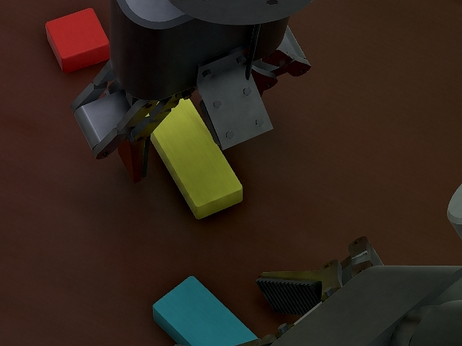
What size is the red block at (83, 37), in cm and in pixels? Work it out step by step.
Real size ≈ 3.2 cm
Edges: (52, 49), (104, 31)
Apparent size = √((104 − 52)² + (49 − 31)²) = 55 px
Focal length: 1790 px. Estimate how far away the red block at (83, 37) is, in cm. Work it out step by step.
Depth = focal length × real size / apparent size = 1790 × 3.2 / 55 = 104.1 cm
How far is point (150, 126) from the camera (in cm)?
89.7
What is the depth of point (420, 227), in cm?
97.3
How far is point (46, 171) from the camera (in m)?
0.998
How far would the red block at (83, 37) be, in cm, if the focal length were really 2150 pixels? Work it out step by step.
Depth = focal length × real size / apparent size = 2150 × 3.2 / 55 = 125.1 cm
